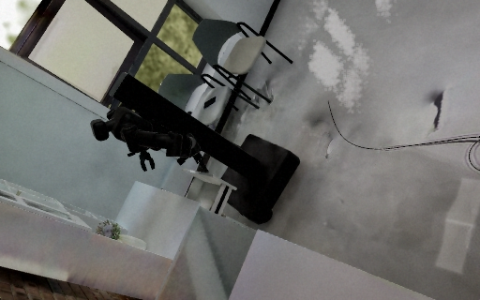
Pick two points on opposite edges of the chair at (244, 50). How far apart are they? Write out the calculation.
Actual size: about 53.8 cm
Endpoints: (223, 77), (259, 33)
Size in the image = sqrt((259 - 223)^2 + (77 - 33)^2) = 57 px
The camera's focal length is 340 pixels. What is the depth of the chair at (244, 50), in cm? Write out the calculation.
Distance from the camera = focal length * actual size / size in the image = 340 * 53.8 / 57 = 320.9 cm
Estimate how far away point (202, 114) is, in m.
3.266
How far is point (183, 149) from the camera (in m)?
1.821
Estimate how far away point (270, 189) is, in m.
2.475
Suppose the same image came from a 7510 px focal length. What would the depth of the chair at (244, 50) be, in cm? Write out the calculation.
Distance from the camera = focal length * actual size / size in the image = 7510 * 53.8 / 57 = 7088.4 cm
